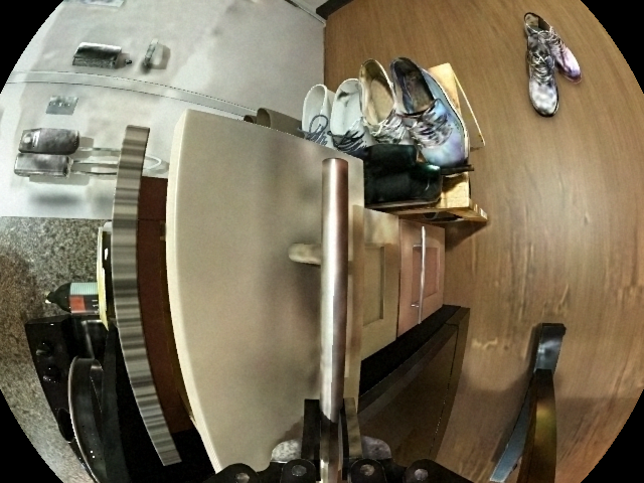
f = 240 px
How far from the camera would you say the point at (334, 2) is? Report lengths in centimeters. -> 104.1 centimeters
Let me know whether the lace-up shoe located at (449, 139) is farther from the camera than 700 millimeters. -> no
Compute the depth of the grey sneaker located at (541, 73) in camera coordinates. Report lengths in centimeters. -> 40.3 centimeters
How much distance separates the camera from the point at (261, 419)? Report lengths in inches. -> 3.8 inches
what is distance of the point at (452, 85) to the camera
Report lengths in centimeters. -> 32.3 centimeters
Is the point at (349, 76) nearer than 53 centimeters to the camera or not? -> no
